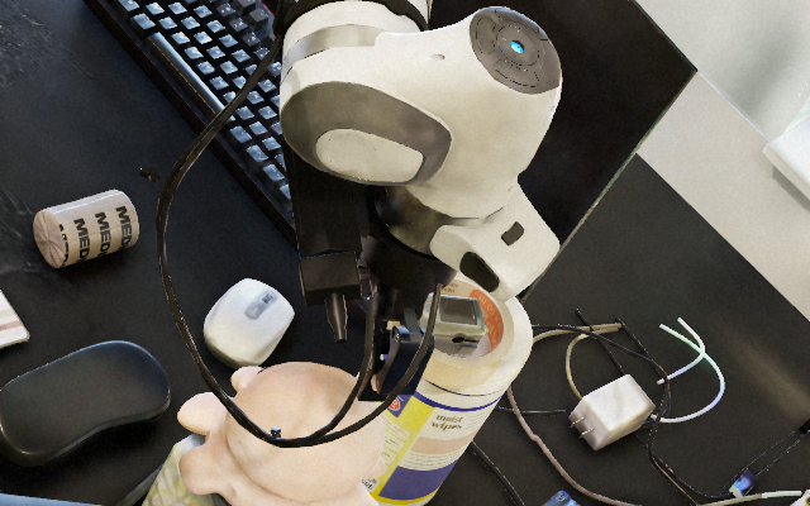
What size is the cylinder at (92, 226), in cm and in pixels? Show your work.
Real size ≈ 8.7 cm
Opposite edges: (36, 242), (136, 214)
Apparent size = √((136 - 36)² + (242 - 214)²) = 104 px
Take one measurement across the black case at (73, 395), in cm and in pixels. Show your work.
Real size ≈ 7.7 cm
Opposite edges: (58, 359), (95, 446)
Apparent size = √((95 - 58)² + (446 - 359)²) = 95 px
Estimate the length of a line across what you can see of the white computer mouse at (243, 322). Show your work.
Real size ≈ 6.2 cm
Opposite edges: (217, 302), (275, 346)
Apparent size = √((275 - 217)² + (346 - 302)²) = 73 px
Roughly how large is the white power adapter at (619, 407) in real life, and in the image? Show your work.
Real size ≈ 6.8 cm
Opposite edges: (578, 430), (645, 394)
Apparent size = √((645 - 578)² + (430 - 394)²) = 76 px
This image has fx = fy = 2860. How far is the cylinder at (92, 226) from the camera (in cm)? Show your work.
Depth = focal length × real size / apparent size = 2860 × 8.7 / 104 = 239.2 cm
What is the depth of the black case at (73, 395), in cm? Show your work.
Depth = focal length × real size / apparent size = 2860 × 7.7 / 95 = 231.8 cm
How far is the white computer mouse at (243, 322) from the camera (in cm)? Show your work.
Depth = focal length × real size / apparent size = 2860 × 6.2 / 73 = 242.9 cm
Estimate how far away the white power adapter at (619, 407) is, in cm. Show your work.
Depth = focal length × real size / apparent size = 2860 × 6.8 / 76 = 255.9 cm
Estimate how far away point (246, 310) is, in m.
2.419
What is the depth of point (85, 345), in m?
2.376
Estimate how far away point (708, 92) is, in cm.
282.4
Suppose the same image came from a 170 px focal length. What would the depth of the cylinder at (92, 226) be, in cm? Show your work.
Depth = focal length × real size / apparent size = 170 × 8.7 / 104 = 14.2 cm
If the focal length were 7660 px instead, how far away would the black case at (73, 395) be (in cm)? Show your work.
Depth = focal length × real size / apparent size = 7660 × 7.7 / 95 = 620.9 cm
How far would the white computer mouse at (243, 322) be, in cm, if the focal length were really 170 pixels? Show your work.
Depth = focal length × real size / apparent size = 170 × 6.2 / 73 = 14.4 cm
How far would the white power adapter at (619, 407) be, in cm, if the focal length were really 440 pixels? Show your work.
Depth = focal length × real size / apparent size = 440 × 6.8 / 76 = 39.4 cm
